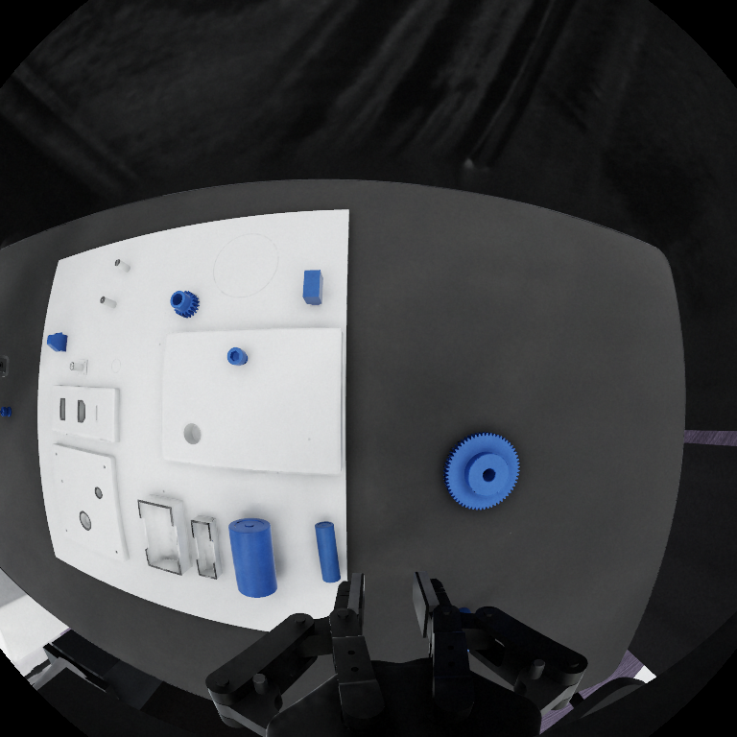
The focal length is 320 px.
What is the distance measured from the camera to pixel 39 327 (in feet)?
0.83

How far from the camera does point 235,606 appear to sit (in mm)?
216

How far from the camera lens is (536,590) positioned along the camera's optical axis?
0.22m

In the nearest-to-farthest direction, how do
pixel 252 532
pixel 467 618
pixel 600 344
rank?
pixel 467 618
pixel 252 532
pixel 600 344

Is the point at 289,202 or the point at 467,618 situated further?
the point at 289,202

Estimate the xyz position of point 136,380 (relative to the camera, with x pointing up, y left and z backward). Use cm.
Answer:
(-1.1, 21.3, -23.9)

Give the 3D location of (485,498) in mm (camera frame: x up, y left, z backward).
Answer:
(-102, -92, -225)

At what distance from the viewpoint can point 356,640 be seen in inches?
3.46

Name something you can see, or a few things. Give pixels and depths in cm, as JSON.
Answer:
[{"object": "large blue gear", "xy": [460, 482], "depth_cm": 22.7}, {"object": "thick blue cylinder", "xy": [257, 549], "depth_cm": 19.5}, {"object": "thin blue rod", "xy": [328, 556], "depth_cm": 21.0}, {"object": "blue block", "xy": [315, 281], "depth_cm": 22.1}]

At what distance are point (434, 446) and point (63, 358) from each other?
1.311 ft

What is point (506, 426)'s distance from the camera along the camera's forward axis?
0.24 meters

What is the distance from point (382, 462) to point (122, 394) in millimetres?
247

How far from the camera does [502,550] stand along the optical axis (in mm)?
229

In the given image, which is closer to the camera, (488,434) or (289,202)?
(488,434)

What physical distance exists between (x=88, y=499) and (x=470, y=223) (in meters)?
0.47

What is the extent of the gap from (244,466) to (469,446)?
0.17 meters

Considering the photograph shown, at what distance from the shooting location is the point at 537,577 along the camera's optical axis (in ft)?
0.74

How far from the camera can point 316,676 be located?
0.21m
